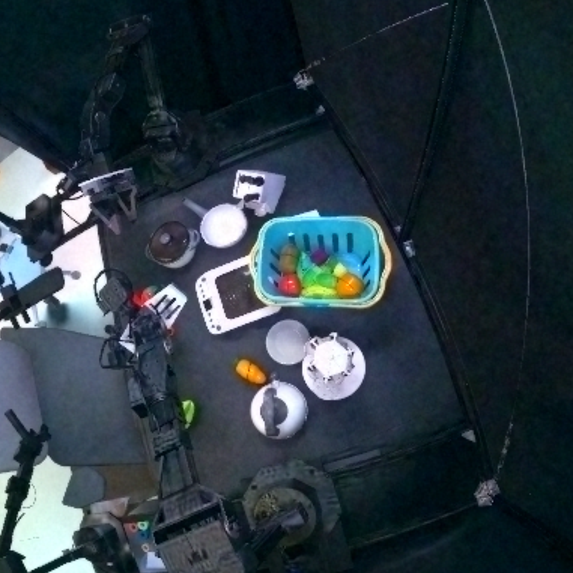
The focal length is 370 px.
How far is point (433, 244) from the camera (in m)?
0.616
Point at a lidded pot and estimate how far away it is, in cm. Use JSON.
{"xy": [163, 248], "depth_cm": 87.6}
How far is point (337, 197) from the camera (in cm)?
84.4
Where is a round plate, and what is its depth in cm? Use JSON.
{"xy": [286, 337], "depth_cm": 82.5}
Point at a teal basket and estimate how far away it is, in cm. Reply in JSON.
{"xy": [354, 263], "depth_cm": 80.7}
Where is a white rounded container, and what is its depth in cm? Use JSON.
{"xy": [295, 417], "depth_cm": 73.8}
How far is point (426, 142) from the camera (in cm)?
41.8
